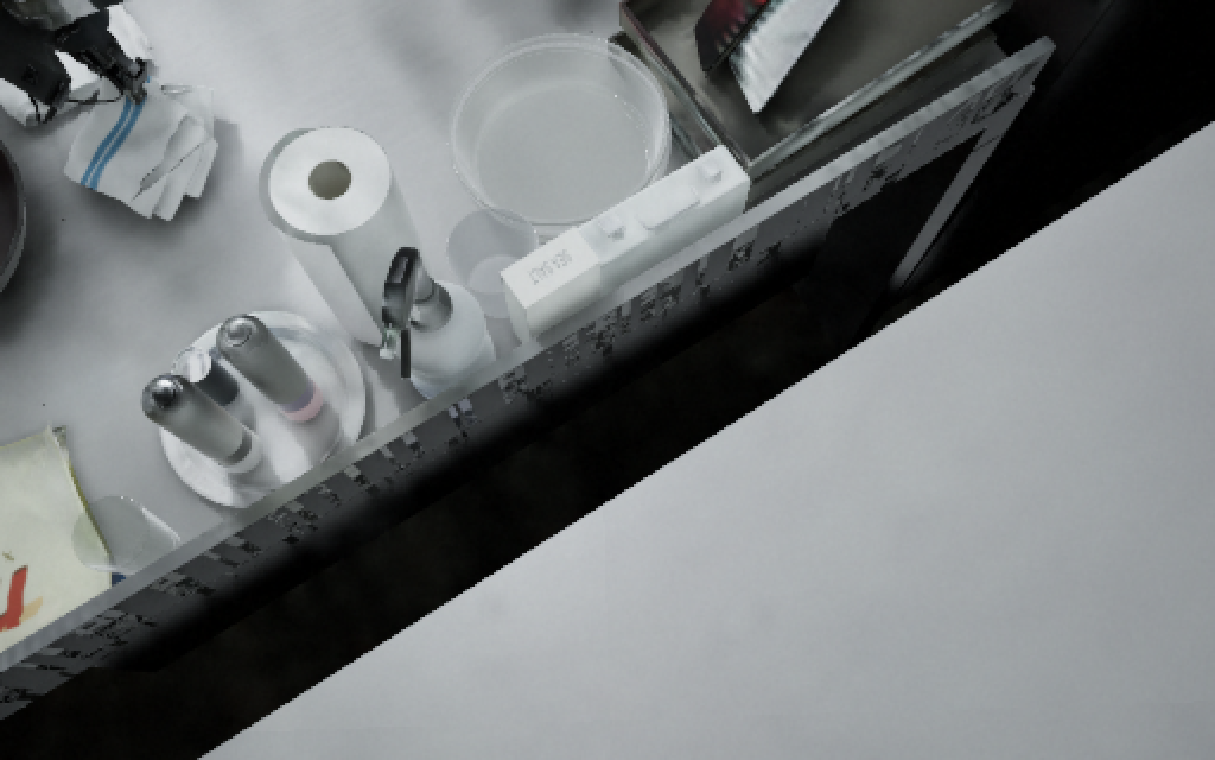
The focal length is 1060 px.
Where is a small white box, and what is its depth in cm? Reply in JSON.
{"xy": [563, 269], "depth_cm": 107.1}
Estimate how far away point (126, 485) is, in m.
1.18
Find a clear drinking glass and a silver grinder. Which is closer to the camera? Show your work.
Clear drinking glass: pixel (112, 540), depth ≈ 111.1 cm
Silver grinder: pixel (240, 352), depth ≈ 99.4 cm
Compare the depths: 99.4 < 111.1
Closer: silver grinder
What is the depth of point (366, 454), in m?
1.09
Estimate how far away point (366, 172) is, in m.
0.98
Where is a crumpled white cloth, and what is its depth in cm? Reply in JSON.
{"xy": [150, 176], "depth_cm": 124.7}
